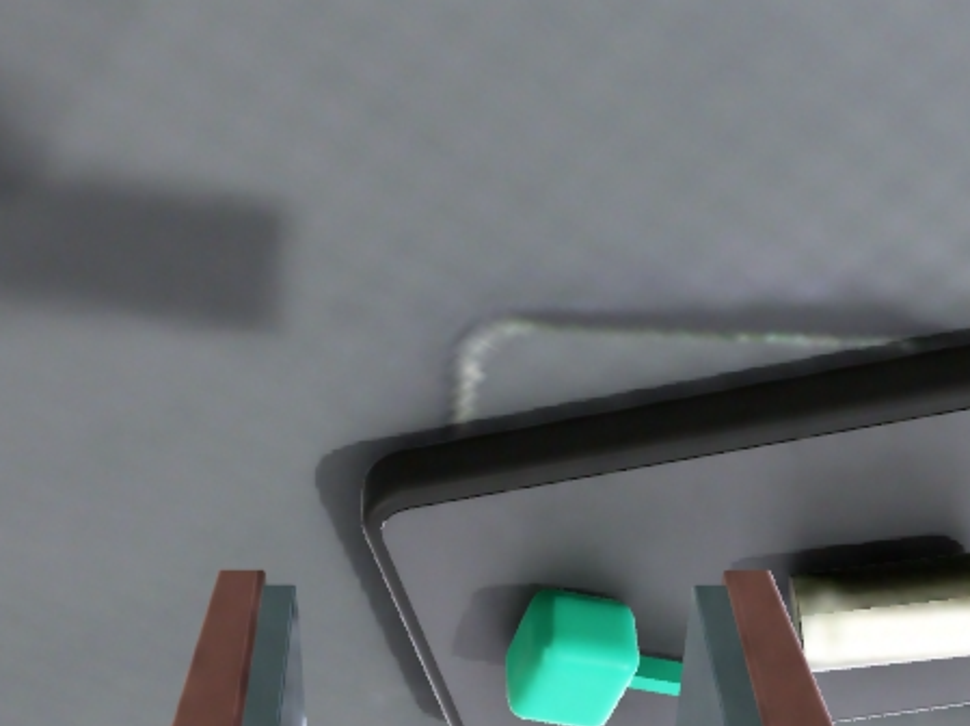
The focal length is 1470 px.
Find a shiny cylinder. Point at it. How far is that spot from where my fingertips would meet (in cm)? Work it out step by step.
Where the fingertips would meet: at (492, 660), depth ~ 14.0 cm
Shiny cylinder: at (940, 586), depth ~ 20.1 cm
Ahead = object depth - fingertip depth = 20.1 - 14.0 = 6.1 cm
Right of the fingertips ~ 6.4 cm
Down from the fingertips ~ 0.1 cm
Total distance = sqrt(ahead**2 + right**2 + down**2) = sqrt(6.1**2 + 6.4**2 + 0.1**2) = 8.8 cm
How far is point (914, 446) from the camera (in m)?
0.194
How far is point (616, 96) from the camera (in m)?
0.170
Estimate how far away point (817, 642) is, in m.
0.203
